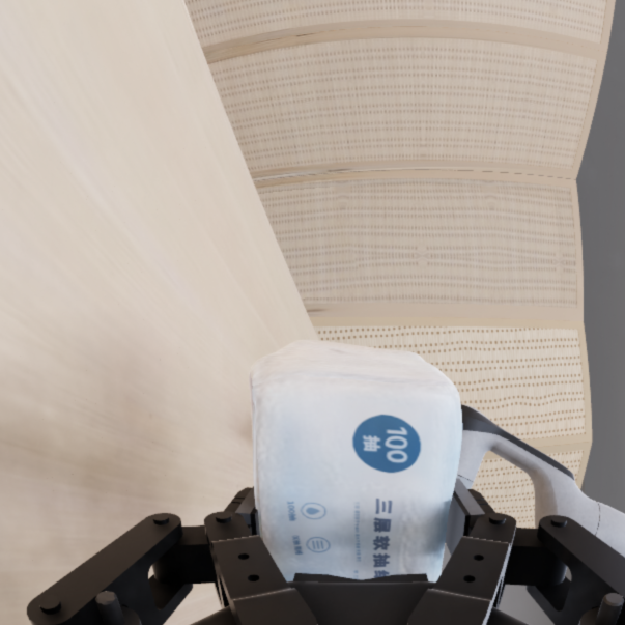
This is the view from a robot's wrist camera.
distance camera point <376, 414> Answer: 10.9 cm
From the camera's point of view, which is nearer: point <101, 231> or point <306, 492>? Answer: point <306, 492>
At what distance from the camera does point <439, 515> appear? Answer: 11.0 cm
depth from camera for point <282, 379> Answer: 11.0 cm
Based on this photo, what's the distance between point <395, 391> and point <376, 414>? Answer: 0.9 cm
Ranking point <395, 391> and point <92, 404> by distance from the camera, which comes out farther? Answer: point <92, 404>
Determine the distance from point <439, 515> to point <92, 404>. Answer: 21.9 cm
